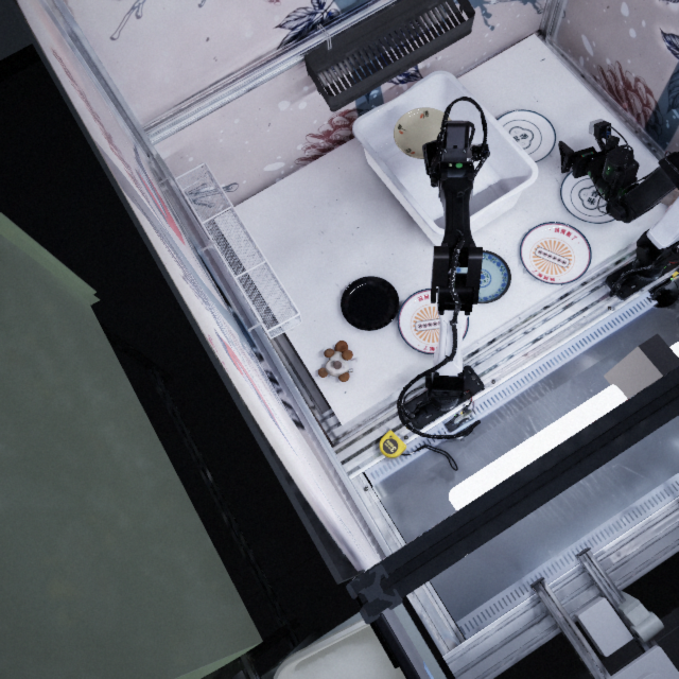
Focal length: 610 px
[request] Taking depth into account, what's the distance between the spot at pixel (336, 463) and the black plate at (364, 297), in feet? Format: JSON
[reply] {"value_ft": 2.0}
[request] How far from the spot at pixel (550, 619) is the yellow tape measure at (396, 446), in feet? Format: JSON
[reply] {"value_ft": 1.6}
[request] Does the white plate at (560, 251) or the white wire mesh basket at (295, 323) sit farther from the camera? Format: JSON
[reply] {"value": "white plate"}
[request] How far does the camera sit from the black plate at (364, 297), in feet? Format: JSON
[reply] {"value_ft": 5.3}
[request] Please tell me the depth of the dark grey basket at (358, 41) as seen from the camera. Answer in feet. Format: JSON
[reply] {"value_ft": 4.6}
